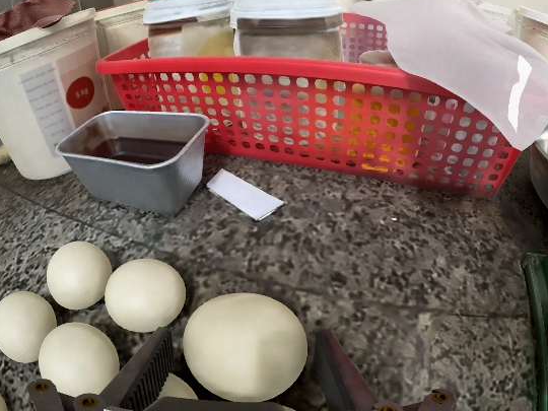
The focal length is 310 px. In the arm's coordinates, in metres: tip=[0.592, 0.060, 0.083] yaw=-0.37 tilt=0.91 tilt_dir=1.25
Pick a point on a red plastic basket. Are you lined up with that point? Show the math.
Red plastic basket: at (432, 148)
Where the gripper would land, going straight down: (247, 350)
Error right in the image ≈ 0.159 m
Error up in the image ≈ 0.130 m
Image right, in the arm's axes = (cos(yaw), sin(yaw)) = (cos(-0.37), sin(-0.37)) = (0.932, -0.362)
Image up, in the arm's axes = (-sin(yaw), cos(yaw)) = (0.362, 0.932)
Move = error right * image right + error up * image up = 0.159 * (0.932, -0.362) + 0.130 * (0.362, 0.932) = (0.195, 0.064) m
New position = tip + move = (0.592, 0.060) + (0.195, 0.064) = (0.787, 0.124) m
Distance to move = sqrt(0.195^2 + 0.064^2) = 0.205 m
Lined up (within 0.02 m)? 0.205 >= 0.02, so no
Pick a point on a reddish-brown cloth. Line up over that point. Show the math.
Reddish-brown cloth: at (51, 5)
Where the gripper would land, going straight down: (247, 350)
Error right in the image ≈ -0.233 m
Error up in the image ≈ 0.278 m
Image right, in the arm's axes = (cos(yaw), sin(yaw)) = (cos(-0.37), sin(-0.37)) = (0.932, -0.362)
Image up, in the arm's axes = (-sin(yaw), cos(yaw)) = (0.362, 0.932)
Move = error right * image right + error up * image up = -0.233 * (0.932, -0.362) + 0.278 * (0.362, 0.932) = (-0.117, 0.343) m
New position = tip + move = (0.592, 0.060) + (-0.117, 0.343) = (0.475, 0.403) m
Distance to move = sqrt((-0.117)^2 + 0.343^2) = 0.362 m
Lined up already (within 0.02 m)? 0.362 >= 0.02, so no
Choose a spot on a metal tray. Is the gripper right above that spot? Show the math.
Metal tray: at (140, 153)
Where the gripper would land, going straight down: (247, 350)
Error right in the image ≈ -0.119 m
Error up in the image ≈ 0.199 m
Image right, in the arm's axes = (cos(yaw), sin(yaw)) = (cos(-0.37), sin(-0.37)) = (0.932, -0.362)
Image up, in the arm's axes = (-sin(yaw), cos(yaw)) = (0.362, 0.932)
Move = error right * image right + error up * image up = -0.119 * (0.932, -0.362) + 0.199 * (0.362, 0.932) = (-0.039, 0.229) m
New position = tip + move = (0.592, 0.060) + (-0.039, 0.229) = (0.553, 0.289) m
Distance to move = sqrt((-0.039)^2 + 0.229^2) = 0.232 m
Lined up (within 0.02 m)? 0.232 >= 0.02, so no
